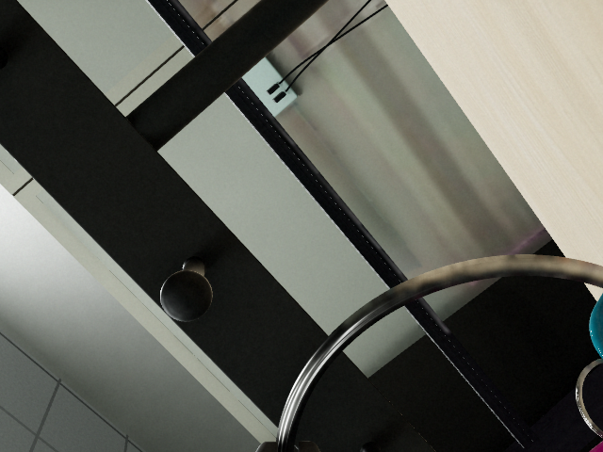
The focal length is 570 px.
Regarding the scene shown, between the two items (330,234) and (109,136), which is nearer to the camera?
(109,136)

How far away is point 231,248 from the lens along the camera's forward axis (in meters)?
0.14

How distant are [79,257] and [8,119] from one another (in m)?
1.40

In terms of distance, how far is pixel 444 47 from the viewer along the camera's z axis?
39.0 cm

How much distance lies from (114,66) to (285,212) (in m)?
0.55

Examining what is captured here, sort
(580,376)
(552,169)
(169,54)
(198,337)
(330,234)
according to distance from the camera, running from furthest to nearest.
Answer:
1. (330,234)
2. (169,54)
3. (552,169)
4. (198,337)
5. (580,376)

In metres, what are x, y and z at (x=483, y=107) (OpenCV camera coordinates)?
(0.130, -0.084, 0.408)

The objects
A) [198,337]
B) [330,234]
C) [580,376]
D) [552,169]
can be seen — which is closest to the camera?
[580,376]

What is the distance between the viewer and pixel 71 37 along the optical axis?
1361mm

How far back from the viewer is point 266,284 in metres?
0.14

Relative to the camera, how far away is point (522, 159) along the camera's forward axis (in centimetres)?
41.8

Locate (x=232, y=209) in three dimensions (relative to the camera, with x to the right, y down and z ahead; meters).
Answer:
(-0.179, -0.042, 1.475)

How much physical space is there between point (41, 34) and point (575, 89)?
0.869ft

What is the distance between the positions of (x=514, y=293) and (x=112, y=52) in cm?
117.3

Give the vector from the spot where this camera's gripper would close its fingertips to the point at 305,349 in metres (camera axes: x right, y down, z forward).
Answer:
(0.004, -0.015, 0.035)

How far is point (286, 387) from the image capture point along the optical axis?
0.475ft

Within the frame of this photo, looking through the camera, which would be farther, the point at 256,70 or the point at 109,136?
the point at 256,70

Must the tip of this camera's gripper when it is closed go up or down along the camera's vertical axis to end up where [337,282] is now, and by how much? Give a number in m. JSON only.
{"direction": "down", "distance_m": 0.105}

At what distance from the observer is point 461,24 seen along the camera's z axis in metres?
0.35

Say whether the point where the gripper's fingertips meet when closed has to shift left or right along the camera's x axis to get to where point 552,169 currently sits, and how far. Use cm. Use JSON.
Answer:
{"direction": "right", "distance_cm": 17.3}

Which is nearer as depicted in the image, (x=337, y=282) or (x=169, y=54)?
(x=169, y=54)

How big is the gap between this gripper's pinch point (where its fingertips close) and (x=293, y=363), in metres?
0.04

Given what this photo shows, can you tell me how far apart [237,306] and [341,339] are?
1.95 inches

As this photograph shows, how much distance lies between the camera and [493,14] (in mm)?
311

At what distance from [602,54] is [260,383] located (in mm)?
223

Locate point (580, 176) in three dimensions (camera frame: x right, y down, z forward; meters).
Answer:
(0.178, -0.031, 0.363)

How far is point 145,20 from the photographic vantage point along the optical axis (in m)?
1.38
